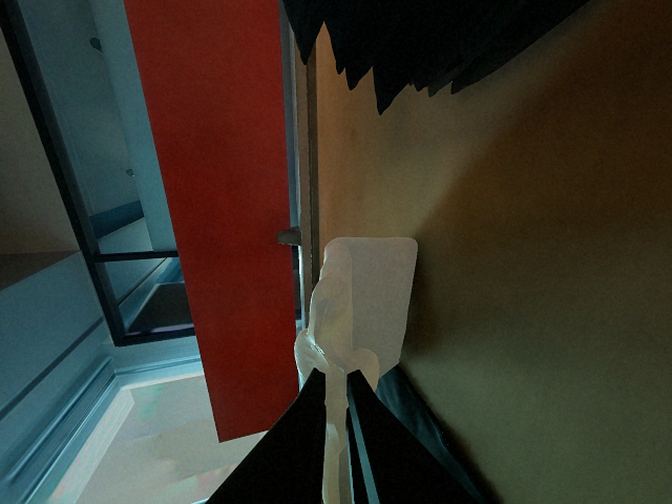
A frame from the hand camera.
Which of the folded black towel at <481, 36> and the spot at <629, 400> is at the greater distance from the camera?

folded black towel at <481, 36>

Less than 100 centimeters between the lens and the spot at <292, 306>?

yes

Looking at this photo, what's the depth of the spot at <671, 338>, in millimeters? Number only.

70

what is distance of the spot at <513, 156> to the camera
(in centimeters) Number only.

11.1

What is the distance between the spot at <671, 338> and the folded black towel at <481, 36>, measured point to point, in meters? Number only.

0.135

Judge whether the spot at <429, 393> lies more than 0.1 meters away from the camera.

yes

